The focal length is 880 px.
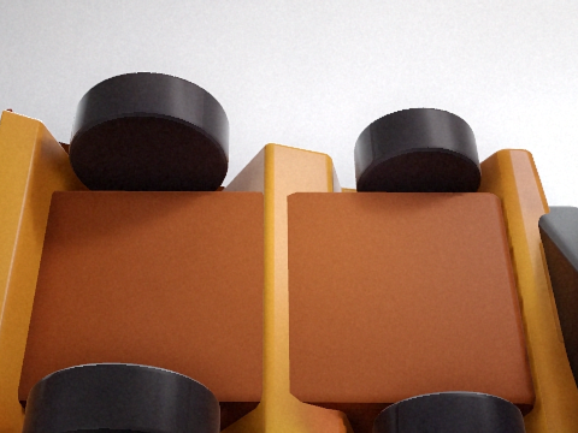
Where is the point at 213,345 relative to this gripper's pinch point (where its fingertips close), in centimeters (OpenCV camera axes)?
(-0.2, 0.5, -1.4)

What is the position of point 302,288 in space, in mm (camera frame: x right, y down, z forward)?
(1, 5, 64)

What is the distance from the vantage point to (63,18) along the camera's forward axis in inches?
4.60

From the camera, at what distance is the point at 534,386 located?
61mm

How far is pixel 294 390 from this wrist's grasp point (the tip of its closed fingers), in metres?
0.02

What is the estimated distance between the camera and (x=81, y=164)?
0.07 m

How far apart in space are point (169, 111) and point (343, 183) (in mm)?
42

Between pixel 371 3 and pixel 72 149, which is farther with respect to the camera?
pixel 371 3

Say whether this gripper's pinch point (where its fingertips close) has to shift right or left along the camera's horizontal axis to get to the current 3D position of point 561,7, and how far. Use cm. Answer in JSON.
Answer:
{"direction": "right", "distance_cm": 3.9}

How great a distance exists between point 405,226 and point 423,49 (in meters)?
0.05

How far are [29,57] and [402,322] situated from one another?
0.232 ft

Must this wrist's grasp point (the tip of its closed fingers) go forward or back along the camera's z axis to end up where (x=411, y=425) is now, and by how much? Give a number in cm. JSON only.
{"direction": "back", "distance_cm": 2.0}

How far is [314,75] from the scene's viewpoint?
0.11 metres

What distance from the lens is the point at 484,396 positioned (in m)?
0.06

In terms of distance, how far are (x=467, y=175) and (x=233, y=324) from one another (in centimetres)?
2.2

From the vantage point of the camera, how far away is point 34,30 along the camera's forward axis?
0.12 m

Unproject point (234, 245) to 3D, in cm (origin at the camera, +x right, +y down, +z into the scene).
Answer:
(-0.4, 0.2, 6.6)

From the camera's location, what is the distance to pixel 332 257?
6.6cm

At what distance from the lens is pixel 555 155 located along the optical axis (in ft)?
0.35

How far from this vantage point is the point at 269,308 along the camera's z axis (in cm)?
6.3

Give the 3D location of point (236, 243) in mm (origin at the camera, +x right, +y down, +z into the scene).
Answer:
(-4, 2, 66)

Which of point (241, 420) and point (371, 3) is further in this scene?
point (371, 3)

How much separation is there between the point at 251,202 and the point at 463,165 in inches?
0.65

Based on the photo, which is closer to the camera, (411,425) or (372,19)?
(411,425)
